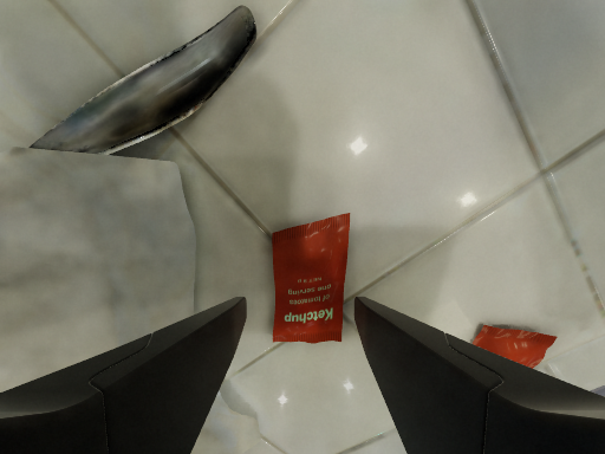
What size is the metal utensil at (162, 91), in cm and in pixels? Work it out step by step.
Actual span ≈ 7.9 cm
Opposite edges: (68, 151), (257, 33)
Span in pixels = √((257 − 68)² + (151 − 33)²) = 223 px
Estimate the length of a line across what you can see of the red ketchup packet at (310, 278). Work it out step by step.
Actual span ≈ 3.5 cm
Opposite edges: (274, 278), (344, 278)
Span in pixels = 344 − 274 = 70 px
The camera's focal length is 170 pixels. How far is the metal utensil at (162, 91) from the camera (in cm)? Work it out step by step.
Depth = focal length × actual span / span in pixels = 170 × 7.9 / 223 = 6.0 cm
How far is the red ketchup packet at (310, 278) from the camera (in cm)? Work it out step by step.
Depth = focal length × actual span / span in pixels = 170 × 3.5 / 70 = 8.5 cm
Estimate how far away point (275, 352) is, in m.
0.106
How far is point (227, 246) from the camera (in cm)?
8.7
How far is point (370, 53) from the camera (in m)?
0.064
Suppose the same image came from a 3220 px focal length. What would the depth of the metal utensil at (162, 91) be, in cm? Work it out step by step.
Depth = focal length × actual span / span in pixels = 3220 × 7.9 / 223 = 114.1 cm
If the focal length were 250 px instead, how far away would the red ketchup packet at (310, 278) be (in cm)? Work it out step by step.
Depth = focal length × actual span / span in pixels = 250 × 3.5 / 70 = 12.5 cm
